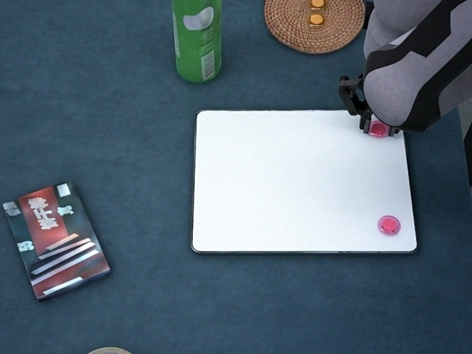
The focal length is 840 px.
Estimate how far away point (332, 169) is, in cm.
115.7
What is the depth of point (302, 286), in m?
1.081
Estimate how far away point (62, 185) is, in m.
1.135
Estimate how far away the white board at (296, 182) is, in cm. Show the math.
Physical span ≈ 29.9 cm
Edge pixels: (192, 182), (411, 182)
Span in pixels = 411 − 192 = 219 px
Depth = focal length × physical span ÷ span in pixels = 840 × 29.9 ÷ 219 = 114.7 cm
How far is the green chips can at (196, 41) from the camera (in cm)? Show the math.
Physical span ≈ 6.6 cm
Edge pixels: (174, 41), (221, 41)
Span in pixels = 221 − 174 = 47 px
Depth = focal length × physical span ÷ span in pixels = 840 × 6.6 ÷ 47 = 118.0 cm
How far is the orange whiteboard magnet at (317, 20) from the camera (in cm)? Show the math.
Physical span ≈ 3.0 cm
Edge pixels: (306, 20), (326, 20)
Span in pixels = 326 − 306 = 20 px
Depth = focal length × physical span ÷ span in pixels = 840 × 3.0 ÷ 20 = 126.0 cm
